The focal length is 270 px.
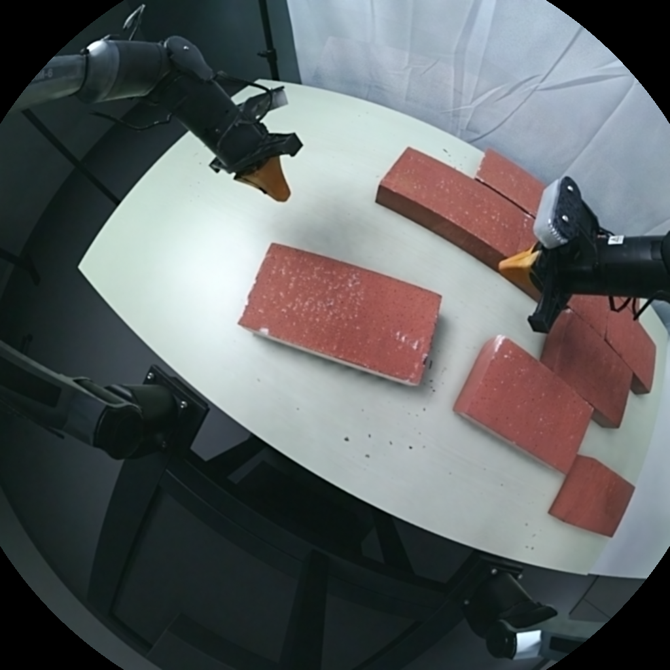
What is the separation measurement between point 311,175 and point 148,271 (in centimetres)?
34.2

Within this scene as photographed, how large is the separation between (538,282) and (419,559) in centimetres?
131.8

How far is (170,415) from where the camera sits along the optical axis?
0.303 metres

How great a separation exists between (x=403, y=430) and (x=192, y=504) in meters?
0.338

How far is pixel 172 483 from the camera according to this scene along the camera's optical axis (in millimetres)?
329

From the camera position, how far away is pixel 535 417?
29.6cm

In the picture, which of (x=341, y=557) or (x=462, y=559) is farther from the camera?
(x=462, y=559)

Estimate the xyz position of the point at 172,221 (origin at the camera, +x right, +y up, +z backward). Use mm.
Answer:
(-307, 214, -421)

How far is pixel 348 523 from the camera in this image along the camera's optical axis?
709 millimetres

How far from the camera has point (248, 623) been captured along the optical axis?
288mm

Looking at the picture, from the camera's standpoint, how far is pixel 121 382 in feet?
3.650

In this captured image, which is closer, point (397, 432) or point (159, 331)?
point (397, 432)

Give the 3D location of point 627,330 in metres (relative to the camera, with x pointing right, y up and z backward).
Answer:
(0.577, 0.008, -0.314)

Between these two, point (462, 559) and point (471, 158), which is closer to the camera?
point (471, 158)

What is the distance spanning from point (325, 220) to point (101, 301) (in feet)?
5.216

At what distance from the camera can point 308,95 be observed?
48.8 cm

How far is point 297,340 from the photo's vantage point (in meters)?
0.322
